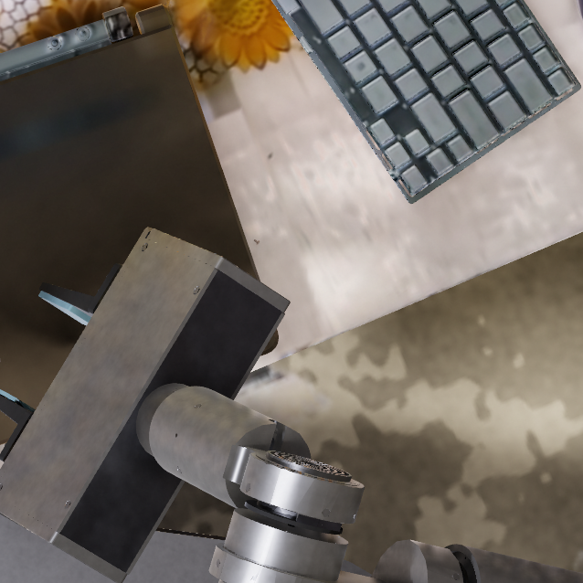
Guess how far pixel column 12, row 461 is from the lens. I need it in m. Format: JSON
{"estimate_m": 1.89}
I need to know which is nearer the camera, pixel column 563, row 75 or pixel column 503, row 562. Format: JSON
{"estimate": "pixel column 503, row 562"}
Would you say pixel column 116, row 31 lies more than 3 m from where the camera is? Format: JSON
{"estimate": false}
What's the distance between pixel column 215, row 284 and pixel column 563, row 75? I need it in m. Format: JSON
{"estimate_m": 0.36}
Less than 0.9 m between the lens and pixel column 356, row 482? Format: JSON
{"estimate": false}
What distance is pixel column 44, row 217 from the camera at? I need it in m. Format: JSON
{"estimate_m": 2.07}
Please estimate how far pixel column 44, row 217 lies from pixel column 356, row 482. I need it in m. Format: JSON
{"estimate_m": 0.40}
